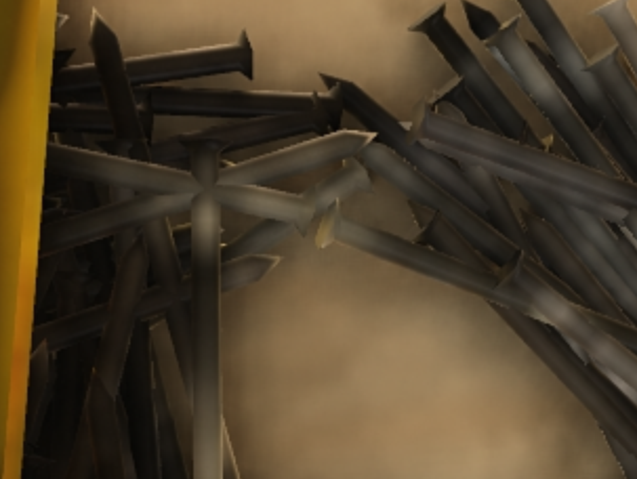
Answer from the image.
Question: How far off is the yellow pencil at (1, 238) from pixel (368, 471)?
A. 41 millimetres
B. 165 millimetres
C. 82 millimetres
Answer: A. 41 millimetres

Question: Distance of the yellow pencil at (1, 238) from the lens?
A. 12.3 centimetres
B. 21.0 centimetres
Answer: A. 12.3 centimetres

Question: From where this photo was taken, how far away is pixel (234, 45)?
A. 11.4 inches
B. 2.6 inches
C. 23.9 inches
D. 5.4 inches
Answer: D. 5.4 inches

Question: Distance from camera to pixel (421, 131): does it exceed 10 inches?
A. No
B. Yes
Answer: A. No

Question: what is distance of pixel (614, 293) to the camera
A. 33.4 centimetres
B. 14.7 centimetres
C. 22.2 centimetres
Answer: B. 14.7 centimetres

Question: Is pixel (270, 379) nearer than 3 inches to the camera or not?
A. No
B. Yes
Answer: A. No

